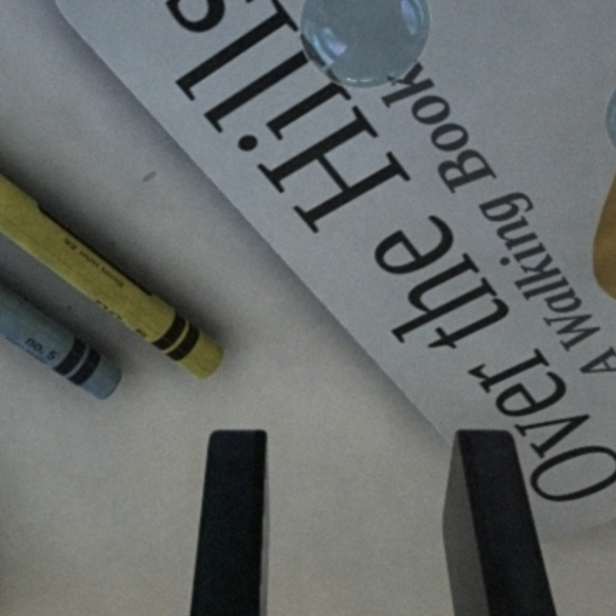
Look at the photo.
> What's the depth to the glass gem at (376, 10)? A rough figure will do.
12 centimeters
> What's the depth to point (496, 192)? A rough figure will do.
15 centimeters
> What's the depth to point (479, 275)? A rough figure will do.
16 centimeters
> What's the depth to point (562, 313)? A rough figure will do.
17 centimeters
